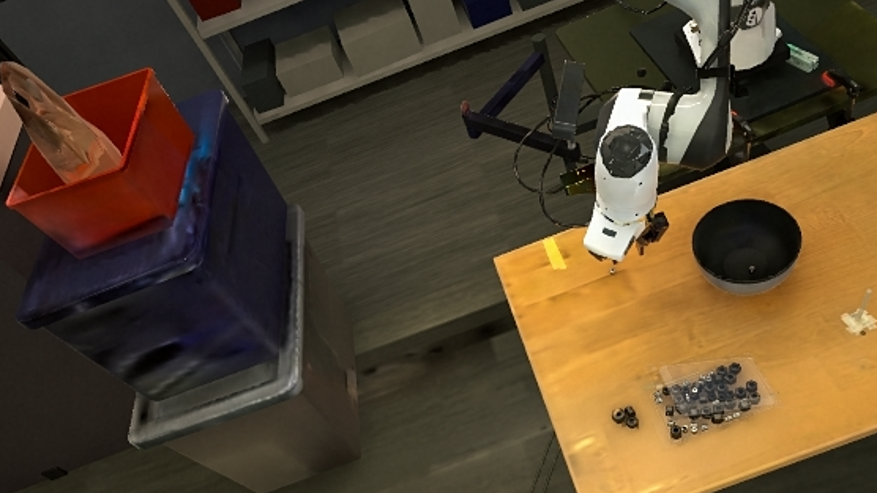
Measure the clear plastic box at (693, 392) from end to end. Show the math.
Actual span ≈ 18.9 cm
Edges: (646, 410), (760, 369)
Span in pixels = √((760 − 646)² + (410 − 369)²) = 121 px
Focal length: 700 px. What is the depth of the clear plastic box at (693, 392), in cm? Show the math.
Distance from the camera = focal length × actual span ÷ span in pixels = 700 × 18.9 ÷ 121 = 109.3 cm
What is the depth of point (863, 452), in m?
1.743
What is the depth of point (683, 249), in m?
1.323
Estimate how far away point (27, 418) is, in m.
2.120
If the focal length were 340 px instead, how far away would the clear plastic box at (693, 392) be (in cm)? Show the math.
Distance from the camera = focal length × actual span ÷ span in pixels = 340 × 18.9 ÷ 121 = 53.1 cm
